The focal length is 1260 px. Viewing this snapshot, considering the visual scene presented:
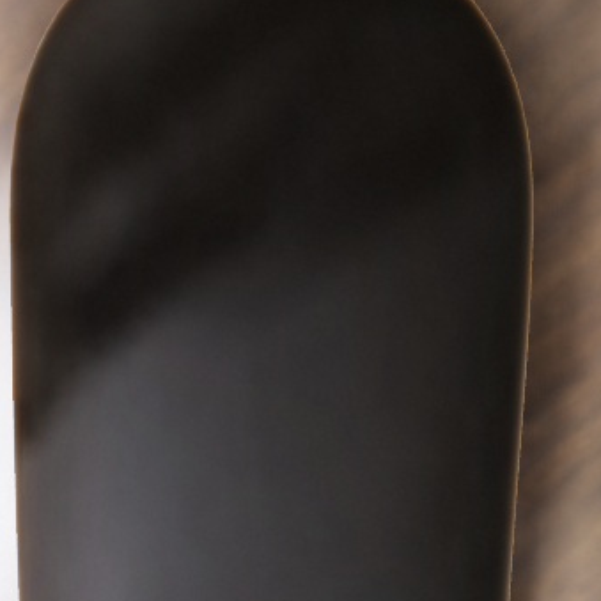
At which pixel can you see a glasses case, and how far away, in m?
(174,179), 0.154 m

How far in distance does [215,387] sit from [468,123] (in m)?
0.046

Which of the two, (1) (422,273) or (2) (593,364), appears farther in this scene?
(2) (593,364)

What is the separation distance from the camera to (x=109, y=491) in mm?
161

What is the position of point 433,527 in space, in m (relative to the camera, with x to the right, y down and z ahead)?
(0.017, 0.030, 0.165)

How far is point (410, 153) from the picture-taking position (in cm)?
15.5

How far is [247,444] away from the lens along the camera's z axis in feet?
0.526

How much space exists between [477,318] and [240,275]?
3.1cm

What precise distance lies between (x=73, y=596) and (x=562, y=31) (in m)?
0.105

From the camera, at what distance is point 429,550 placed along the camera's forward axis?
0.543 feet

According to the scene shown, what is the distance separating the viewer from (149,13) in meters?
0.153

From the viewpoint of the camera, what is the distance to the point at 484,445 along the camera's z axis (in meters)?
0.164

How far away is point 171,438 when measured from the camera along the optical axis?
0.160m

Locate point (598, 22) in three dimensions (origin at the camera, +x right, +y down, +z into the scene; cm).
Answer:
(4.4, -4.1, 18.3)

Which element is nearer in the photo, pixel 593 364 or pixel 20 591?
pixel 20 591

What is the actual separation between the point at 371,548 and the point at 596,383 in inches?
2.10

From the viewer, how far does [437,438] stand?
0.162 metres
